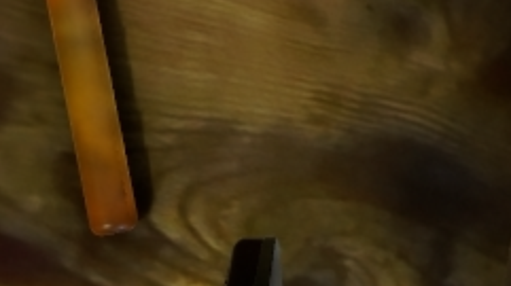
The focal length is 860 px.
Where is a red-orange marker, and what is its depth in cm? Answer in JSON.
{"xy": [77, 30], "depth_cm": 21.9}
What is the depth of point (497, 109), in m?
0.244
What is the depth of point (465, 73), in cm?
24.4
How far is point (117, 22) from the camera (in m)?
0.232
